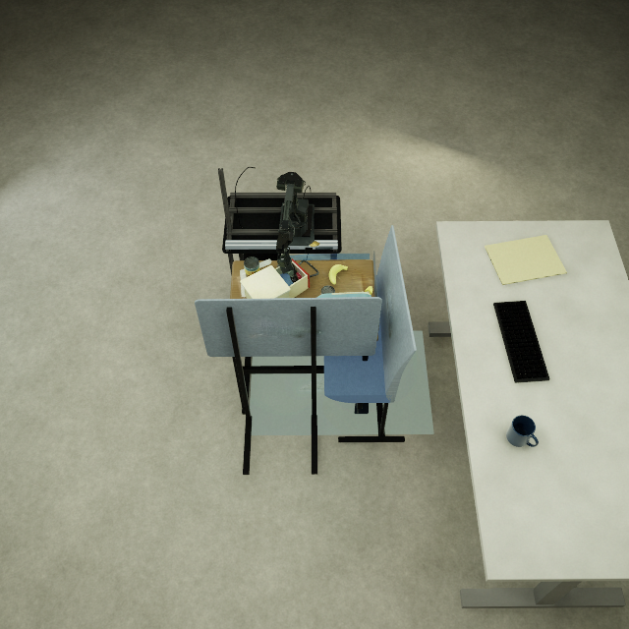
**From the camera's point of view, which is nearer: the computer keyboard seen at [514, 327] or the point at [256, 440]? Reply in plain English.**
Should be the computer keyboard seen at [514, 327].

**is the open drawer seen at [295, 289] further away than 6.6 m from cam**
no

**Pick the farther one: the point at [335, 579] or the mug seen at [524, 431]. Reply in plain English.**
The point at [335, 579] is more distant.

